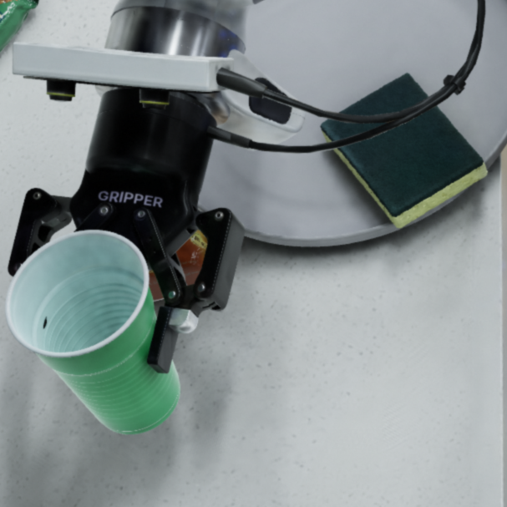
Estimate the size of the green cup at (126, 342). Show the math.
Physical size ≈ 13.1 cm
Opposite edges: (34, 252), (179, 394)
Size in the image = √((179 - 34)² + (394 - 252)²) = 203 px
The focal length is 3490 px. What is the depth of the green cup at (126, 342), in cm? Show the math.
Depth = focal length · physical size / size in the image = 3490 · 13.1 / 203 = 225.2 cm
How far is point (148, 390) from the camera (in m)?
2.153
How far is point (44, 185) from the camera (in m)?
2.406
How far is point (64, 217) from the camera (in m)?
2.195
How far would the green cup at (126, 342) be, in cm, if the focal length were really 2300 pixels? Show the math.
Depth = focal length · physical size / size in the image = 2300 · 13.1 / 203 = 148.4 cm
